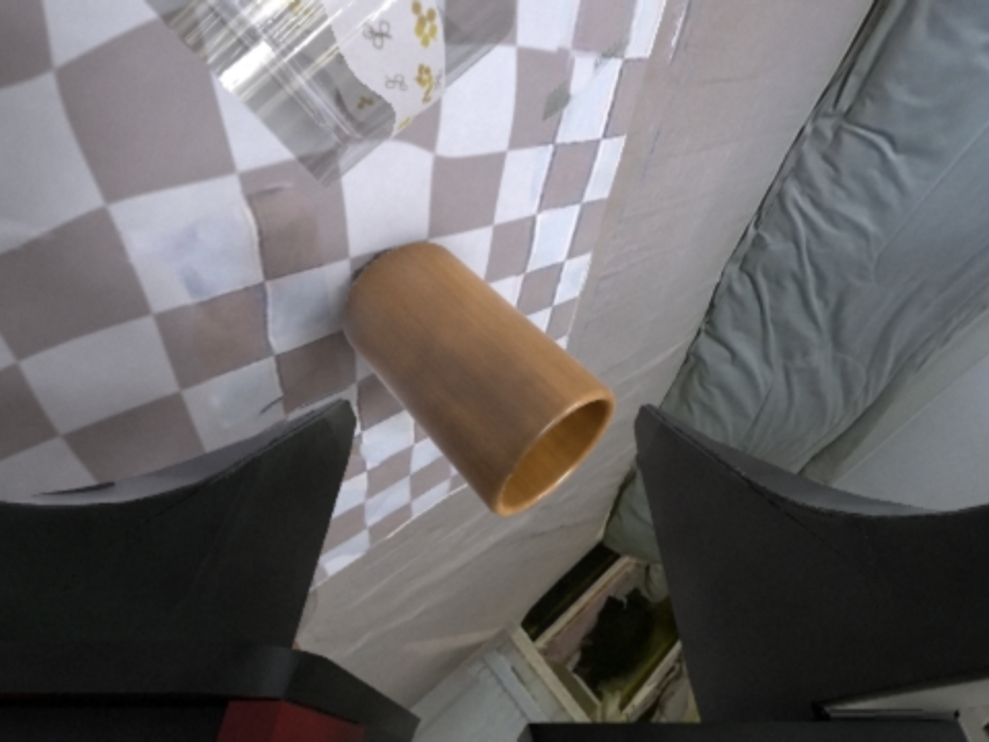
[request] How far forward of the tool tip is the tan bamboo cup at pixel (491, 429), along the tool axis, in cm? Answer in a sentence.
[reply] In the gripper's forward direction, the gap from the tips to the tan bamboo cup at pixel (491, 429) measures 1.5 cm.
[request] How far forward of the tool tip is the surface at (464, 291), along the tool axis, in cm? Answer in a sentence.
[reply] In the gripper's forward direction, the gap from the tips to the surface at (464, 291) measures 8.0 cm.
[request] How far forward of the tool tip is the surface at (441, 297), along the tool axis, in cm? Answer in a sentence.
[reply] In the gripper's forward direction, the gap from the tips to the surface at (441, 297) measures 7.5 cm.
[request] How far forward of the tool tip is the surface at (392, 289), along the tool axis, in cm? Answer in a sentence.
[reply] In the gripper's forward direction, the gap from the tips to the surface at (392, 289) measures 8.2 cm.
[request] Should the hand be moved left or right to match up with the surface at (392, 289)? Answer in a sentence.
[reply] To bring the tool in line with the surface at (392, 289), nudge it left.
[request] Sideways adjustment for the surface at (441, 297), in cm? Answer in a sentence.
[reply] The lateral move that lines the hand up with the surface at (441, 297) is 2.7 cm to the left.
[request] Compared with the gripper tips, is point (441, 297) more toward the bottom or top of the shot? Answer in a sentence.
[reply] Point (441, 297) is nearer the top of the shot than the gripper tips.
